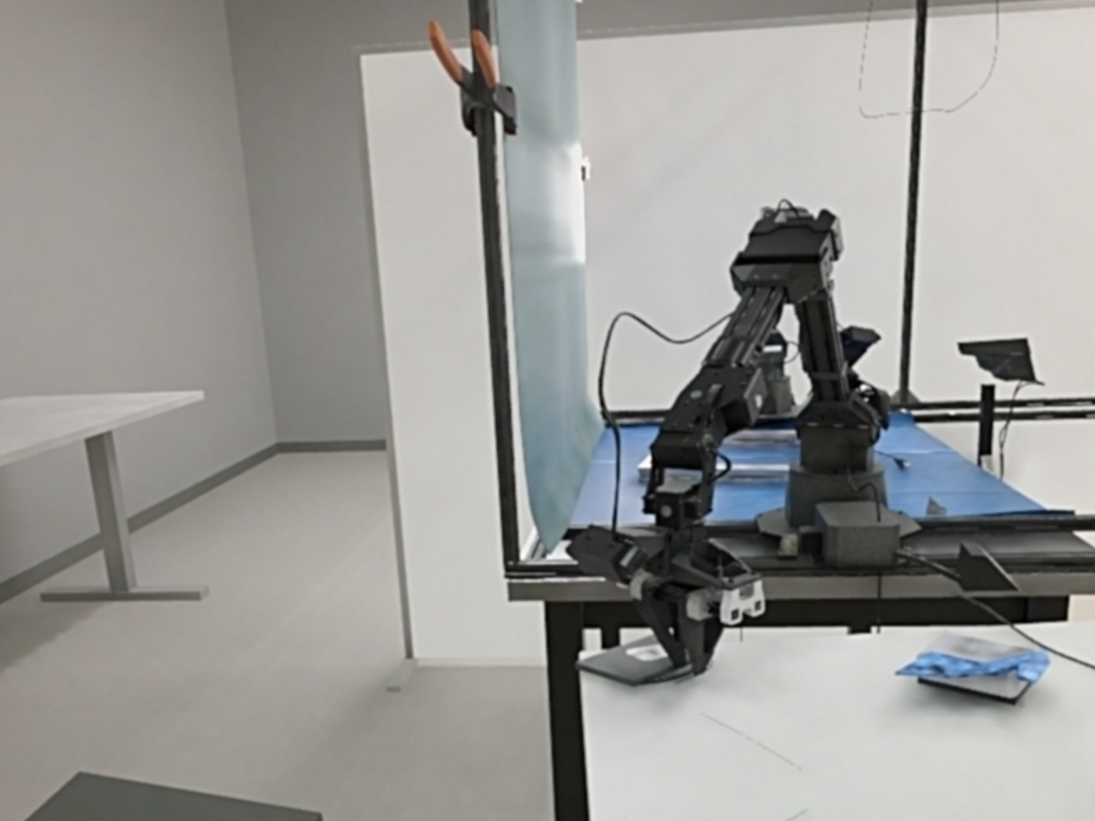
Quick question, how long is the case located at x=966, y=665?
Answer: 107 mm
